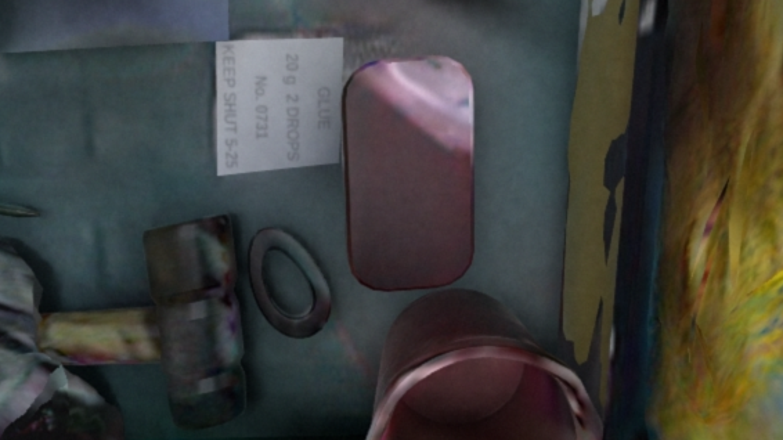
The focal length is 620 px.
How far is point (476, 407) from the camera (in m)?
0.266
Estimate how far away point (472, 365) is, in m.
0.263
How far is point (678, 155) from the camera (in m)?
0.152
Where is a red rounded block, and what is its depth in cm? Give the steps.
Location: (397, 150)
Edges: (404, 58), (414, 289)
Apparent size = sqrt((414 - 404)**2 + (289 - 58)**2) = 231 px
Real size ~ 8.1 cm
Distance = focal length * real size / apparent size = 620 * 8.1 / 231 = 21.7 cm
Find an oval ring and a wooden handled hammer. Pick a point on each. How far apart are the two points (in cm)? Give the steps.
Oval ring: at (309, 320), depth ~ 24.6 cm
Wooden handled hammer: at (191, 284), depth ~ 22.8 cm
Gap in the image plane ~ 4.4 cm
Depth gap = 24.6 - 22.8 = 1.8 cm
Total distance = sqrt(gap in the image plane**2 + depth gap**2) = sqrt(4.4**2 + 1.8**2) = 4.8 cm
